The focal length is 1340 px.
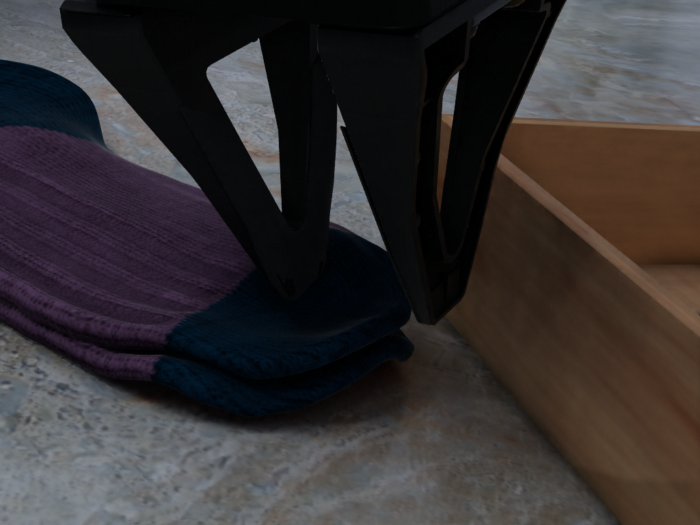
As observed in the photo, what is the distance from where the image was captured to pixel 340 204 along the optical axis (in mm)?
409

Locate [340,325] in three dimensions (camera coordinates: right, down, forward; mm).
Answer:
(-2, 14, 287)

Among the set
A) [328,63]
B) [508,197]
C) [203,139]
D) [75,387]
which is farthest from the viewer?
[508,197]

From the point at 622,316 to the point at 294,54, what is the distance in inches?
3.50

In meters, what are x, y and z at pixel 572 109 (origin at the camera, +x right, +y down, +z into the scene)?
(0.092, -0.063, 0.554)

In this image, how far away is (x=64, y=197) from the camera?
34.2 centimetres

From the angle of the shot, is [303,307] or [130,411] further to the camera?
[303,307]

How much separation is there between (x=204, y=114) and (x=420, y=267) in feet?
0.17

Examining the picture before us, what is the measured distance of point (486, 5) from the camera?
22.7 centimetres

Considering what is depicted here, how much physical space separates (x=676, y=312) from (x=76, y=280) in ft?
0.44

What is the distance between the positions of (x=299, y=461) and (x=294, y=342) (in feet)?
0.08

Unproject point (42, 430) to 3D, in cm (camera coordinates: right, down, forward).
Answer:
(-6.1, 3.3, 26.5)

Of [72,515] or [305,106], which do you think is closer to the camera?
[72,515]

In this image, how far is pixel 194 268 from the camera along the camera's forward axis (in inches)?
12.23

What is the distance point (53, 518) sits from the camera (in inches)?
9.37

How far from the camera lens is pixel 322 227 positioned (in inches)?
11.70

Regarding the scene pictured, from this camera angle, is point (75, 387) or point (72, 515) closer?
point (72, 515)

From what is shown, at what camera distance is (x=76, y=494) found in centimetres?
24.6

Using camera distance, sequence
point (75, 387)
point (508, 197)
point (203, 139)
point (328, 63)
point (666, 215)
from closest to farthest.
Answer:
point (328, 63), point (203, 139), point (75, 387), point (508, 197), point (666, 215)

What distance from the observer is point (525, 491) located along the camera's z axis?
0.27 m

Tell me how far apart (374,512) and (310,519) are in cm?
1.3

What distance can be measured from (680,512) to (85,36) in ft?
0.46

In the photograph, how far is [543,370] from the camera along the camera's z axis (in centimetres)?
29.2
